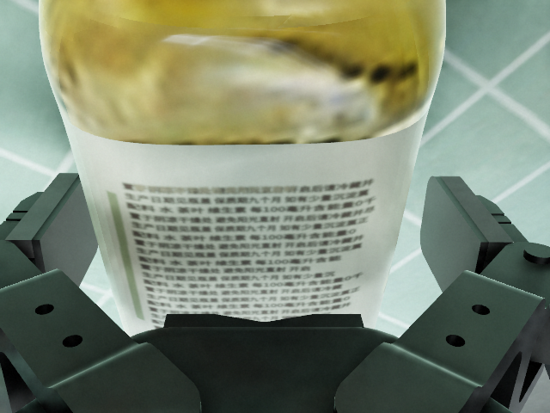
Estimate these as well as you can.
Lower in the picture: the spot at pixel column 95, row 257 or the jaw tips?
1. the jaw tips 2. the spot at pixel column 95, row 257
2.
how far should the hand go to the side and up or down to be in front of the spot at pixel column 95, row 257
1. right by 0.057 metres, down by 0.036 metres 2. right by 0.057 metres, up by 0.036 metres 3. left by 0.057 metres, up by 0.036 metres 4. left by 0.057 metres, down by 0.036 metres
4.
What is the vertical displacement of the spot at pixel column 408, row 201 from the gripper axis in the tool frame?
down by 0.013 metres
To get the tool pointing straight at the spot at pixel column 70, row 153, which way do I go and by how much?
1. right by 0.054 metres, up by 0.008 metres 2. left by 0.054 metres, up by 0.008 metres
2.
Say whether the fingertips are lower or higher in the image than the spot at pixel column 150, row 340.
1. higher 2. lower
1.
